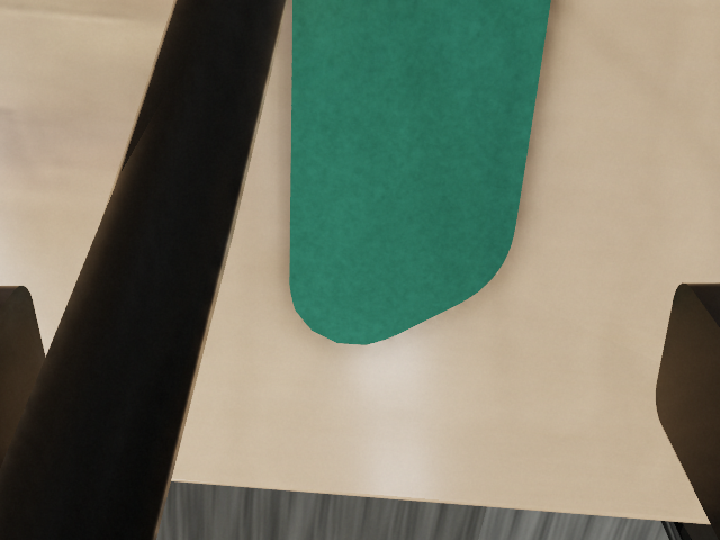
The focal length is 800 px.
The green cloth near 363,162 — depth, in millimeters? 222 millimeters
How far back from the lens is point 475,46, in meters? 0.206 meters
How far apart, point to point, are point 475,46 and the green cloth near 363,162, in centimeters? 4.3 centimeters
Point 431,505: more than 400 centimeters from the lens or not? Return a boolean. false
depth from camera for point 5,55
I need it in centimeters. 21.5 centimeters
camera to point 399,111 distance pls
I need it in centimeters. 21.5 centimeters
